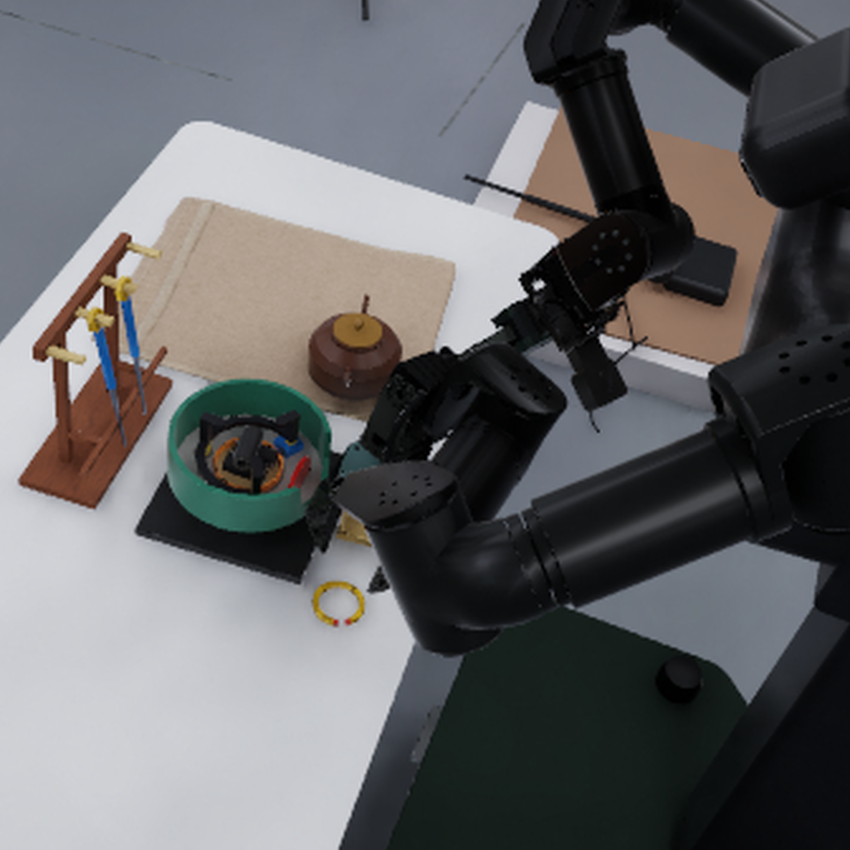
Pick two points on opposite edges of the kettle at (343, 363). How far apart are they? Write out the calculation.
Physical span ≈ 11.6 cm
Edges: (316, 384), (391, 329)
Apparent span = √((391 - 316)² + (384 - 329)²) = 93 px
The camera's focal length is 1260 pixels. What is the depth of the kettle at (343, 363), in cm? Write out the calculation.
Distance = focal length × physical span / apparent span = 1260 × 11.6 / 93 = 157.2 cm
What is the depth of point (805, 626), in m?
1.46
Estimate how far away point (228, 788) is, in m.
1.20
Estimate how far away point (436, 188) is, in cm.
323.0
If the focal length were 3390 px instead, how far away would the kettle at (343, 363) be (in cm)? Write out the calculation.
Distance = focal length × physical span / apparent span = 3390 × 11.6 / 93 = 422.8 cm
